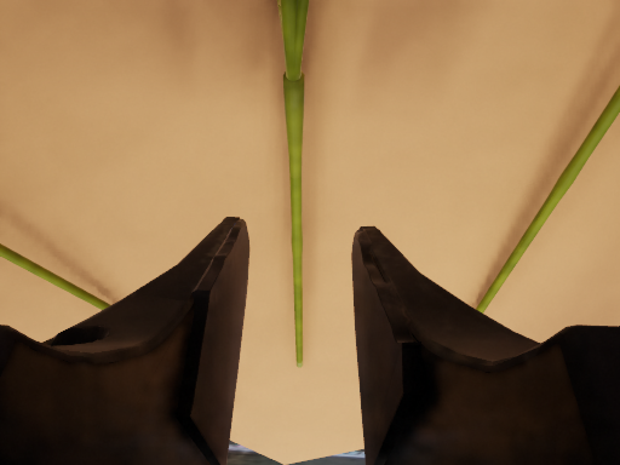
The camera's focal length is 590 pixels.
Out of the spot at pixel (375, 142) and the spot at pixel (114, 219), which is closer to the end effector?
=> the spot at pixel (375, 142)
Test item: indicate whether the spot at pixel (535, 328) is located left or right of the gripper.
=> right
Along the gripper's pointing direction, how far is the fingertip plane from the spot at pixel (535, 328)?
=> about 4.5cm
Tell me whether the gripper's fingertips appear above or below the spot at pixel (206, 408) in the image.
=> above
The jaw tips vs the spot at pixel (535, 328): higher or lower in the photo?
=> higher
